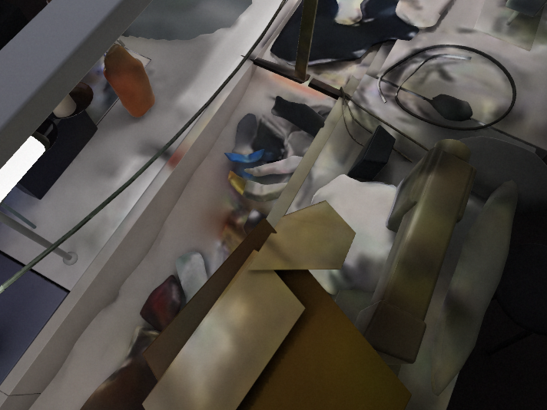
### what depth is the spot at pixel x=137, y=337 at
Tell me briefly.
The depth is 39 in.

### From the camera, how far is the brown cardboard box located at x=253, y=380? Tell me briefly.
The depth is 22 in.

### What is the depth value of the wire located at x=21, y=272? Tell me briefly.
Around 17 in.

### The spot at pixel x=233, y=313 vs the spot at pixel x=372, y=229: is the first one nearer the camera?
yep

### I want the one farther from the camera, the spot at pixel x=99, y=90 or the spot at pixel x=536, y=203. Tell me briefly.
That's the spot at pixel x=99, y=90.

